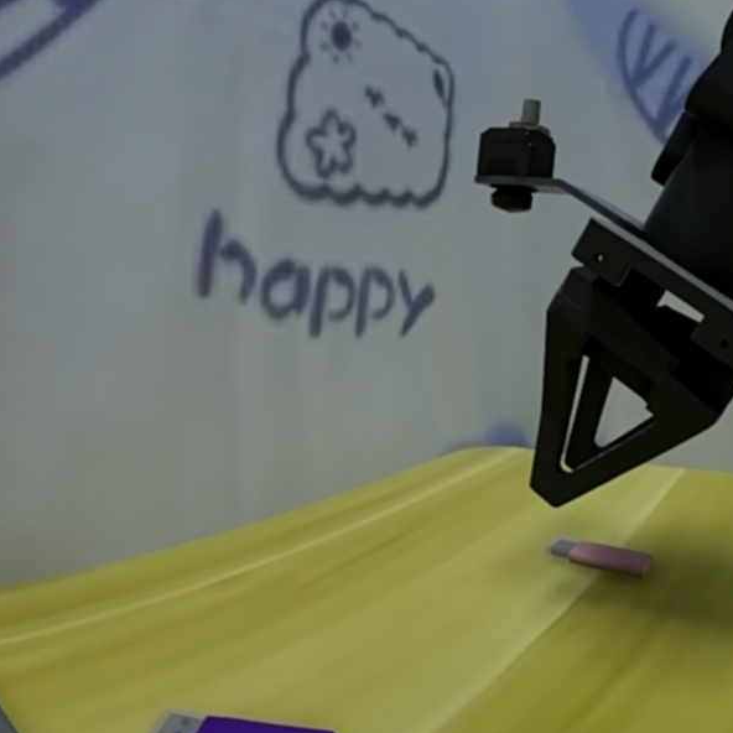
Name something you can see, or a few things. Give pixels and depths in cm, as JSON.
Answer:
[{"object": "pink usb drive", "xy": [623, 556], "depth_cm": 24.8}]

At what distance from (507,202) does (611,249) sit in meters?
0.075

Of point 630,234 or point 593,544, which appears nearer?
point 630,234

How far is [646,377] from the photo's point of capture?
0.554ft

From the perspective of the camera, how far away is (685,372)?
0.159m

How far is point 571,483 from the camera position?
0.201 metres

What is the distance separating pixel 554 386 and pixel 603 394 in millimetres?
49

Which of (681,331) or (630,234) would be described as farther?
(681,331)

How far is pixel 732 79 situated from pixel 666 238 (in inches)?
2.18

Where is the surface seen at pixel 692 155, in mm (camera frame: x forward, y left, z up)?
(158, -106, 66)

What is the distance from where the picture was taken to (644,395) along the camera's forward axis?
0.562 feet

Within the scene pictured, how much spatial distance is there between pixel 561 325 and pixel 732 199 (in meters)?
0.068

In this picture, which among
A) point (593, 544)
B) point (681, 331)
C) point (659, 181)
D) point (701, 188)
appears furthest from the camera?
point (593, 544)

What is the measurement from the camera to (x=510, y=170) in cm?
21.3

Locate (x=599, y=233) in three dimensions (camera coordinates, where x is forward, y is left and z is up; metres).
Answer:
(0.155, -0.067, 0.038)

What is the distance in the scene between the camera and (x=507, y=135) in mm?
210

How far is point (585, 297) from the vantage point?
172mm

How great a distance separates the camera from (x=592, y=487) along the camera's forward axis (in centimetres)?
19.4
